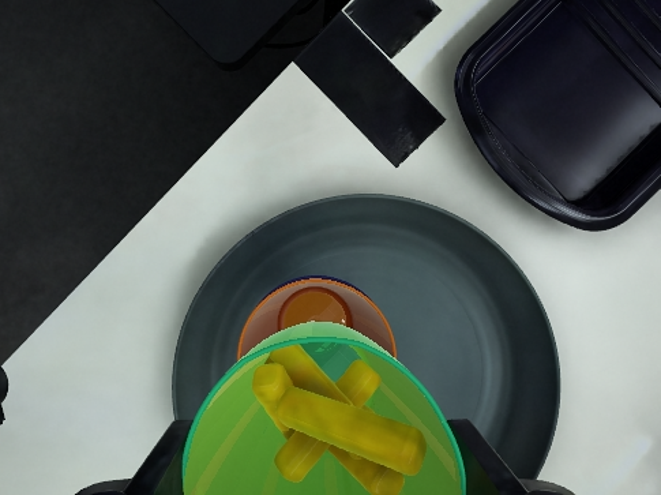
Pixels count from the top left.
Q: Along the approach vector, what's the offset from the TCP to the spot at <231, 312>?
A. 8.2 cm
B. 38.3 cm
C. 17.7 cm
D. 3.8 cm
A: C. 17.7 cm
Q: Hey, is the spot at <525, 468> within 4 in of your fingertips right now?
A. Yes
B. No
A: B. No
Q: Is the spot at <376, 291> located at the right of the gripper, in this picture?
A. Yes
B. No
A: A. Yes
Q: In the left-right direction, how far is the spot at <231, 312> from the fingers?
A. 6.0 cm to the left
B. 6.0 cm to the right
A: A. 6.0 cm to the left
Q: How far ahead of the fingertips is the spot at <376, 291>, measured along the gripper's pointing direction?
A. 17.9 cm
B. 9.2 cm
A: A. 17.9 cm
